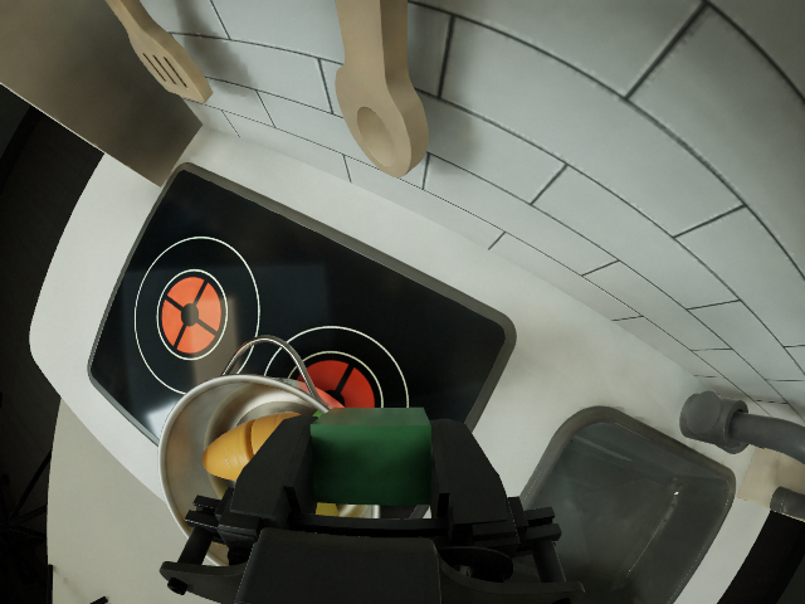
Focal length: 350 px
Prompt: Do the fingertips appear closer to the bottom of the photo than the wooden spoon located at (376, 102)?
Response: Yes

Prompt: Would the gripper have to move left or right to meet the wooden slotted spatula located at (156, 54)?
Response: Left

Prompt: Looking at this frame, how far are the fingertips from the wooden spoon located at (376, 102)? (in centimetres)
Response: 10.7 cm

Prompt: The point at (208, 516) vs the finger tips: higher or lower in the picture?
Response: Lower

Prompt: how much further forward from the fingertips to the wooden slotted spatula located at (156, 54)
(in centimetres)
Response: 3.8 cm

